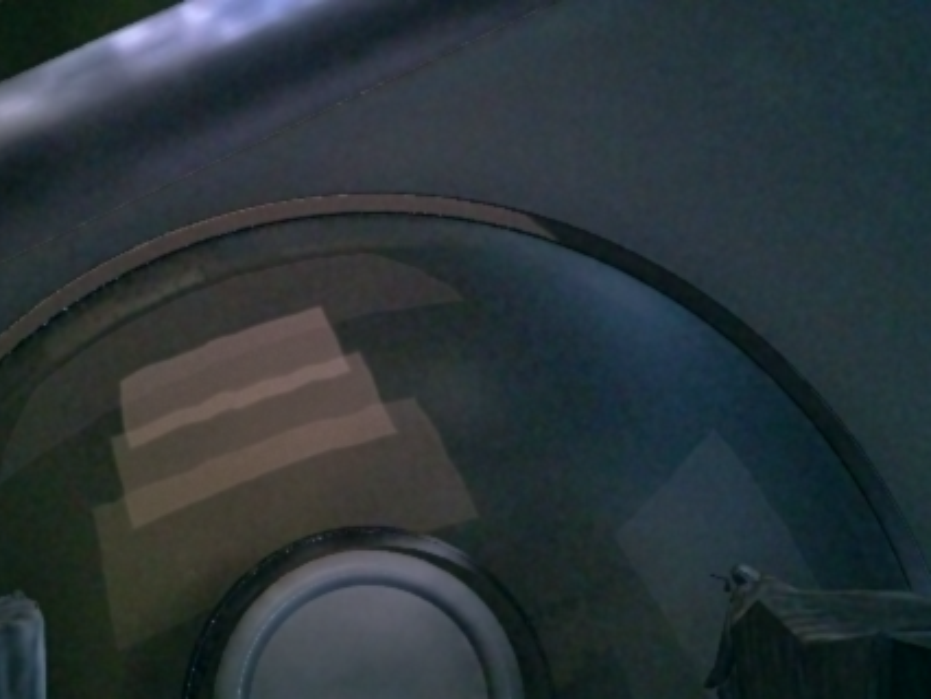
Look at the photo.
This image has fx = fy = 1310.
Input: Would a move to the left bring the gripper in line with the surface at (868, 276)? Return a boolean.
Output: False
Input: Verify: TCP axis passes within 1 inch of the surface at (337, 46). Return a boolean.
Output: False
Input: My fingers vs the surface at (630, 210): how far apart, left to right (inches)? Leave out the unit. Count right as positive.
Output: 1.2
Input: In gripper-forward terms, how far away is the surface at (630, 210) from the tips (inches)? Leave out the unit.
Output: 2.2
